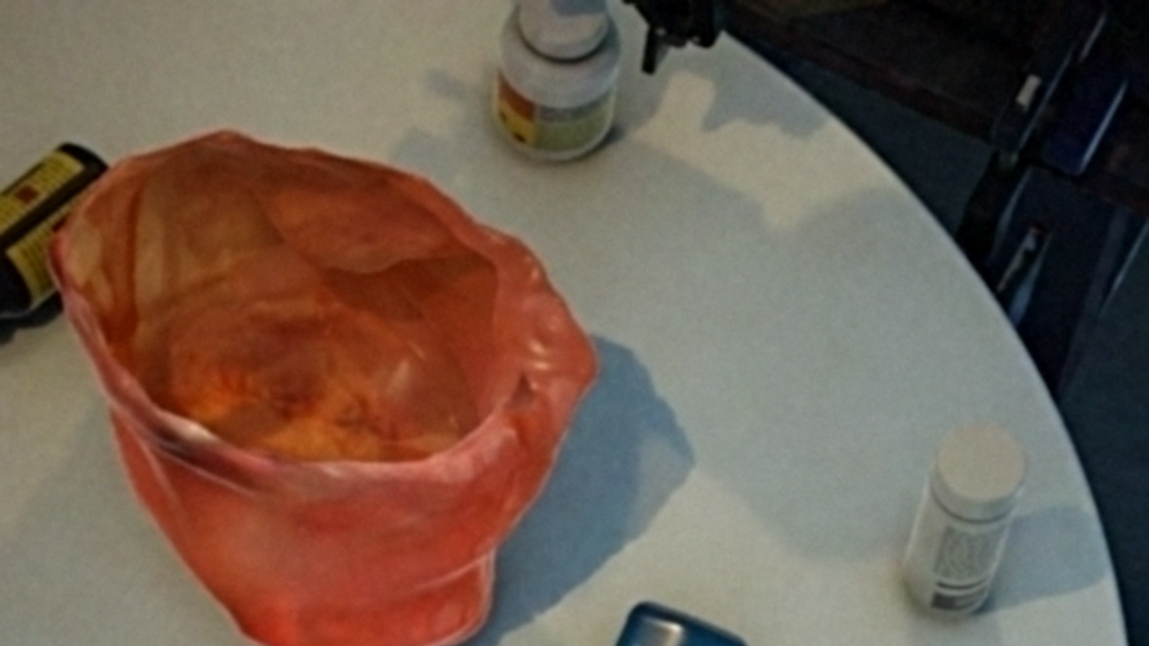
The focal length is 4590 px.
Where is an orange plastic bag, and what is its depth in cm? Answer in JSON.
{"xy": [347, 397], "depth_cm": 215.3}
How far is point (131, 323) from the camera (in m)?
2.126
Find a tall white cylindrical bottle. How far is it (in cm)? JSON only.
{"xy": [947, 545], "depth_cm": 207.6}
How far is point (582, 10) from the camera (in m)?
2.161
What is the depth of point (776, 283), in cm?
221.2
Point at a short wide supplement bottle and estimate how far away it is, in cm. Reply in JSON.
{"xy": [529, 86], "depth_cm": 217.5}
